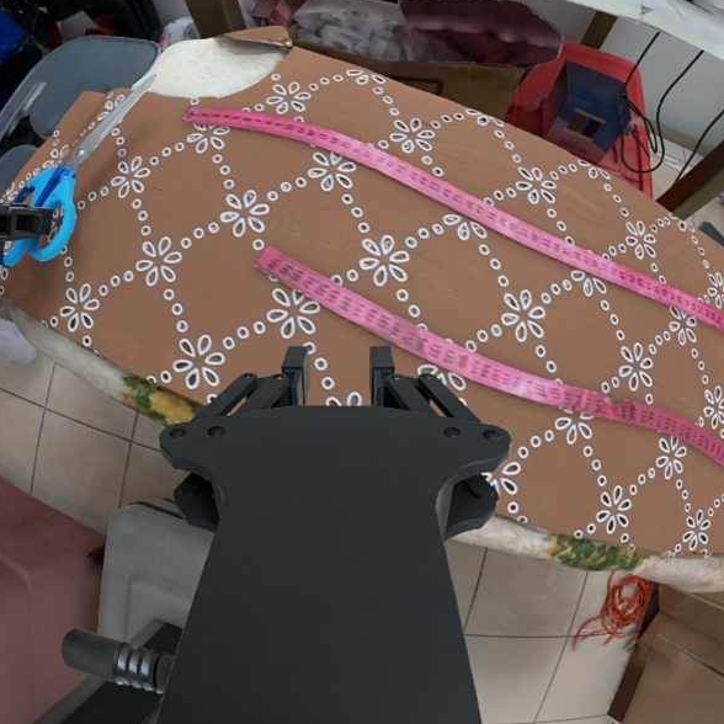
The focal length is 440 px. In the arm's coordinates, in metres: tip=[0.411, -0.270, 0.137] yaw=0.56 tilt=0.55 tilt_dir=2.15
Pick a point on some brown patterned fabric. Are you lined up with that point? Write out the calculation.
Brown patterned fabric: pixel (154, 286)
Where the gripper would land: (345, 388)
Error right in the image ≈ -0.135 m
Error up in the image ≈ 0.068 m
Image right, in the arm's axes = (cos(yaw), sin(yaw)) = (cos(0.56), sin(0.56)) = (0.847, 0.531)
Image up, in the arm's axes = (-sin(yaw), cos(yaw)) = (-0.531, 0.847)
Move = error right · image right + error up · image up = -0.135 · (0.847, 0.531) + 0.068 · (-0.531, 0.847) = (-0.150, -0.014) m
Goal = tip + move = (0.411, -0.270) + (-0.150, -0.014) = (0.261, -0.284) m
Length of the move = √((-0.150)² + (-0.014)²) = 0.151 m
Lined up (within 0.02 m)? 0.151 ≥ 0.02, so no
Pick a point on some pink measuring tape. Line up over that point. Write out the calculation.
Pink measuring tape: pixel (272, 266)
Where the gripper would land: (345, 388)
Error right in the image ≈ -0.049 m
Error up in the image ≈ 0.080 m
Image right, in the arm's axes = (cos(yaw), sin(yaw)) = (cos(0.56), sin(0.56)) = (0.847, 0.531)
Image up, in the arm's axes = (-sin(yaw), cos(yaw)) = (-0.531, 0.847)
Move = error right · image right + error up · image up = -0.049 · (0.847, 0.531) + 0.080 · (-0.531, 0.847) = (-0.084, 0.042) m
Goal = tip + move = (0.411, -0.270) + (-0.084, 0.042) = (0.327, -0.228) m
Length of the move = √((-0.084)² + 0.042²) = 0.094 m
Already lined up (within 0.02 m)? 0.094 ≥ 0.02, so no
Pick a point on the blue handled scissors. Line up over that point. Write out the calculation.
Blue handled scissors: pixel (49, 196)
Where the gripper would land: (345, 388)
Error right in the image ≈ -0.208 m
Error up in the image ≈ 0.121 m
Image right, in the arm's axes = (cos(yaw), sin(yaw)) = (cos(0.56), sin(0.56)) = (0.847, 0.531)
Image up, in the arm's axes = (-sin(yaw), cos(yaw)) = (-0.531, 0.847)
Move = error right · image right + error up · image up = -0.208 · (0.847, 0.531) + 0.121 · (-0.531, 0.847) = (-0.240, -0.008) m
Goal = tip + move = (0.411, -0.270) + (-0.240, -0.008) = (0.171, -0.278) m
Length of the move = √((-0.240)² + (-0.008)²) = 0.240 m
Already lined up (within 0.02 m)? 0.240 ≥ 0.02, so no
